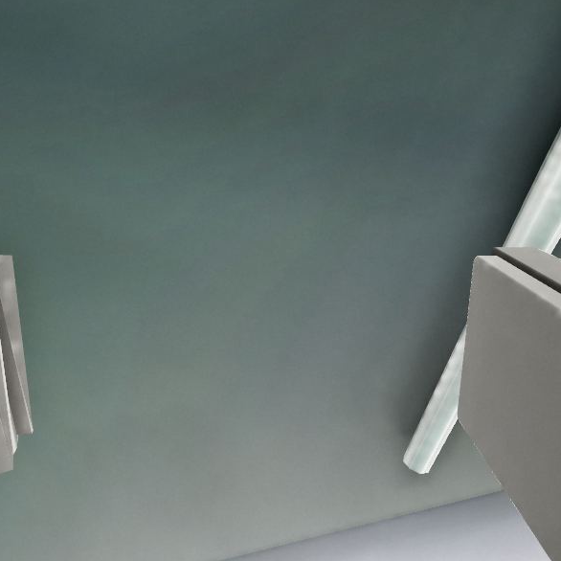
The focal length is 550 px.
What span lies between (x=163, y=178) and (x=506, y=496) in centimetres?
12.7

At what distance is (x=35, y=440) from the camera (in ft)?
0.439

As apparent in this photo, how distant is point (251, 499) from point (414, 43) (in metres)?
0.117

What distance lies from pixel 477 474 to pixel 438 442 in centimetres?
2.7

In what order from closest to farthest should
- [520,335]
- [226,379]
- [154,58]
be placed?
[520,335], [154,58], [226,379]

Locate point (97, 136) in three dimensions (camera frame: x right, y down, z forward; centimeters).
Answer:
(-3.6, -2.9, 10.9)

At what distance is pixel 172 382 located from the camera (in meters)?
0.131

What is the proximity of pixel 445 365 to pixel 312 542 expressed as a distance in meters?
0.064

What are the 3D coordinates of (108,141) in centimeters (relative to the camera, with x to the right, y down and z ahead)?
(-3.4, -2.8, 10.9)

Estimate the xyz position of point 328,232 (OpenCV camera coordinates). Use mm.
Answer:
(11, -11, 120)

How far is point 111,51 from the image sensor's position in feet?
0.339

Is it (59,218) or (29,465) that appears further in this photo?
(29,465)

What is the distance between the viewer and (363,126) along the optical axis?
0.112m

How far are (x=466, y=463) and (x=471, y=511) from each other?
17mm

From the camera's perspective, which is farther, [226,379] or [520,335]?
[226,379]

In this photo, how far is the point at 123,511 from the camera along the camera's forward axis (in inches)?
5.68

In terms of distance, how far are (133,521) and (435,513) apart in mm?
83

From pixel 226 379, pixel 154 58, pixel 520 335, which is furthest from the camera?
pixel 226 379

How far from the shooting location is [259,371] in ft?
0.433

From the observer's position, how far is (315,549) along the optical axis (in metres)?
0.155

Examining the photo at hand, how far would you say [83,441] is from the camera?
0.443 ft

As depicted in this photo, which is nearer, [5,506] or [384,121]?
[384,121]

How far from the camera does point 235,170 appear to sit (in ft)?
0.372
